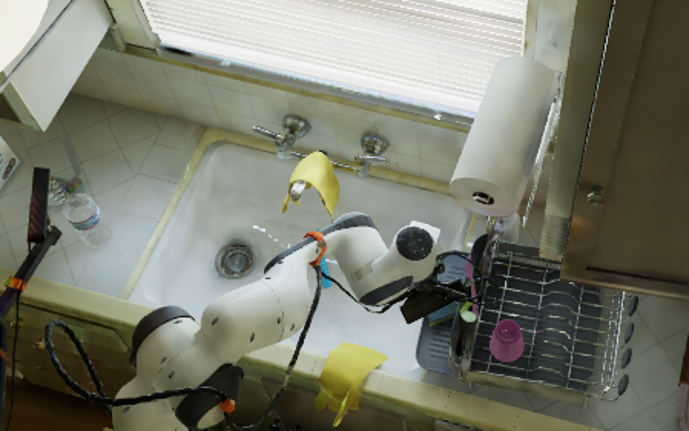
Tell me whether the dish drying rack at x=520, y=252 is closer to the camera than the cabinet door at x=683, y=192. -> nope
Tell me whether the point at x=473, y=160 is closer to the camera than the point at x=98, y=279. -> yep
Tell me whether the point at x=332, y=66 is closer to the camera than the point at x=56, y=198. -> yep
